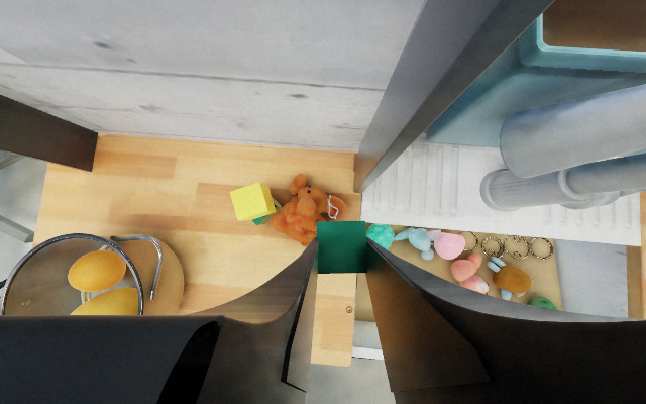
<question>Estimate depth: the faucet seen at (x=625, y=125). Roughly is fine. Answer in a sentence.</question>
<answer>The depth of the faucet seen at (x=625, y=125) is 8 cm.</answer>
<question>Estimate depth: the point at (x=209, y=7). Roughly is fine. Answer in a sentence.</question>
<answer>The depth of the point at (x=209, y=7) is 9 cm.</answer>
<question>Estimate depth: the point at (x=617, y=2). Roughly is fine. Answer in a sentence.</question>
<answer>The depth of the point at (x=617, y=2) is 10 cm.</answer>
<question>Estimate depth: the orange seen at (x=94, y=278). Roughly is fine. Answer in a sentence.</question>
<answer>The depth of the orange seen at (x=94, y=278) is 20 cm.</answer>
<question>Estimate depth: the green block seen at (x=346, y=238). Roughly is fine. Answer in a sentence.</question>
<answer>The depth of the green block seen at (x=346, y=238) is 12 cm.</answer>
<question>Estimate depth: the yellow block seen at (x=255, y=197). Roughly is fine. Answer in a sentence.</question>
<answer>The depth of the yellow block seen at (x=255, y=197) is 19 cm.</answer>
